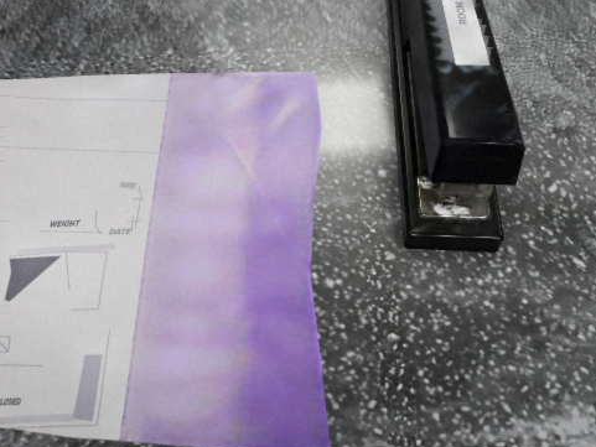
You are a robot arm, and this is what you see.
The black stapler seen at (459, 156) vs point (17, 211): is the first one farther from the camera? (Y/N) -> N
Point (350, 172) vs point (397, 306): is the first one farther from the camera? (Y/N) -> Y
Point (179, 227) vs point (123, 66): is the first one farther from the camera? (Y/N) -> N
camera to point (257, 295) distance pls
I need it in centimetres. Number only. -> 24.7
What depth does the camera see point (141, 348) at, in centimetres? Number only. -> 23.2
